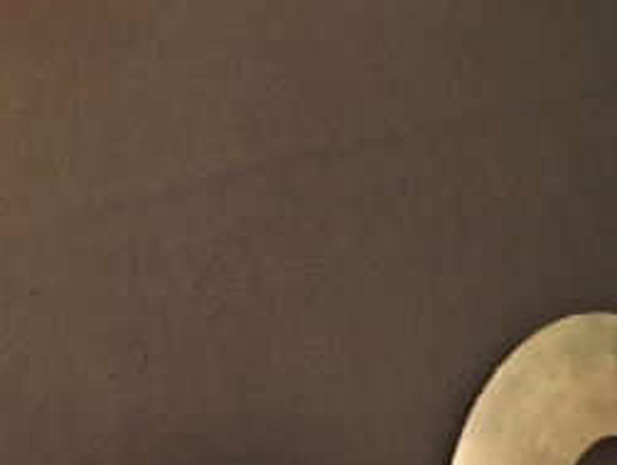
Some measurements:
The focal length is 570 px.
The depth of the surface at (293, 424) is 16.1 cm.
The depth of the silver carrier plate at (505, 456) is 16.1 cm.
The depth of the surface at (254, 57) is 21.7 cm.
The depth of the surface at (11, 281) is 16.1 cm.
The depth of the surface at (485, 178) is 21.4 cm.
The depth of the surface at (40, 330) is 15.7 cm.
